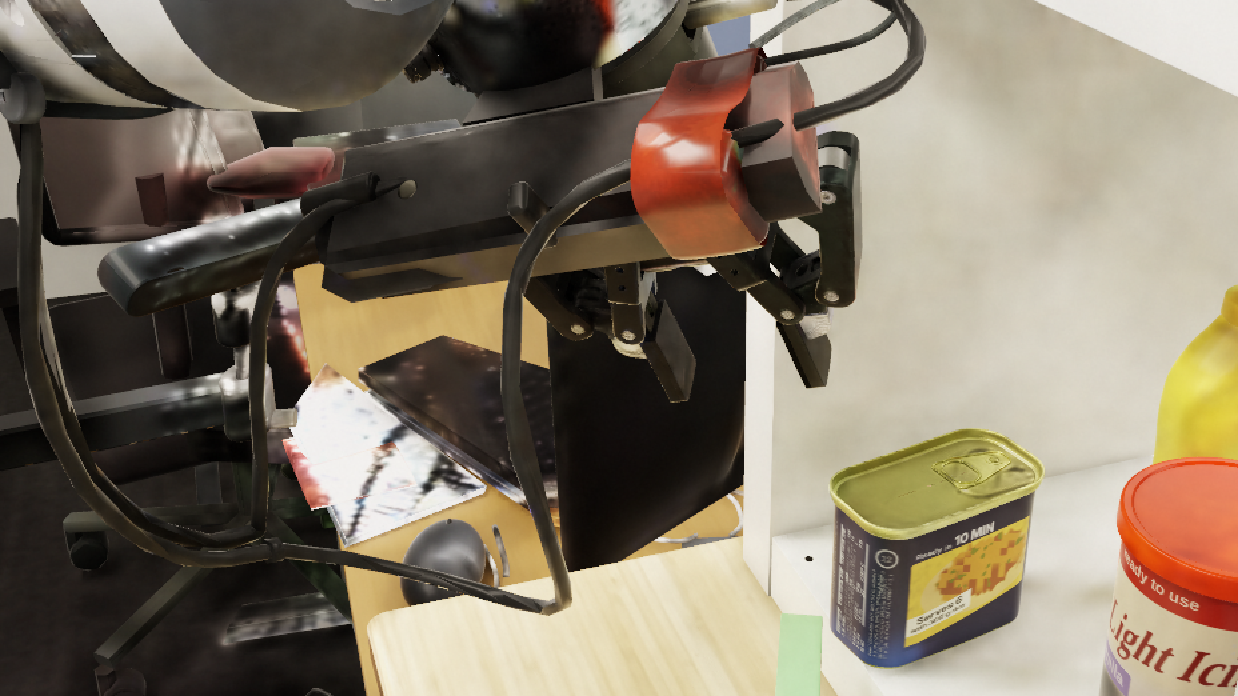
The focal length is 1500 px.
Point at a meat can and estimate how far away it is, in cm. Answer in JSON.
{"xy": [963, 495], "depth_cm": 68.6}
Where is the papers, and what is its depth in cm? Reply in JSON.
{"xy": [340, 406], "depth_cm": 157.5}
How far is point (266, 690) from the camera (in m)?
2.26
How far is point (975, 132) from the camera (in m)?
0.72
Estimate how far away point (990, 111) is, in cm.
72.1
